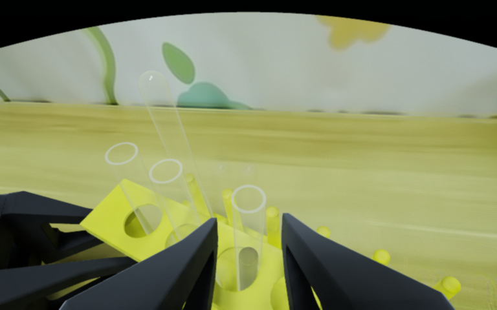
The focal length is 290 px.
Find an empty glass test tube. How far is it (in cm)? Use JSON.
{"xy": [168, 173], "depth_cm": 13.5}
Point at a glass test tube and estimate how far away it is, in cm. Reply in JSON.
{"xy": [244, 220], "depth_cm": 11.0}
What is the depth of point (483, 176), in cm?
27.5
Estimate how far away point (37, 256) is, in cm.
21.9
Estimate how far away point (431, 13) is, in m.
0.016
